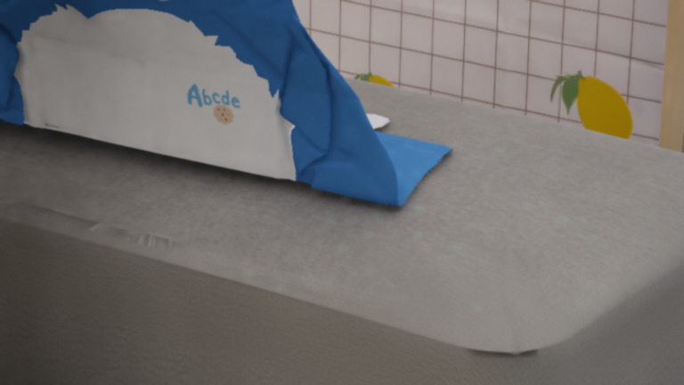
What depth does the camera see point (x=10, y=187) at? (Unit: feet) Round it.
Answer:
8 feet
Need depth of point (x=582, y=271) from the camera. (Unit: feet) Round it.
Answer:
8 feet
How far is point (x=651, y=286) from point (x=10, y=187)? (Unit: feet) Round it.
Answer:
2 feet
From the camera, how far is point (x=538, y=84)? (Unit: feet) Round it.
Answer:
11 feet
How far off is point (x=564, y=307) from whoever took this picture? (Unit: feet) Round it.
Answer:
8 feet
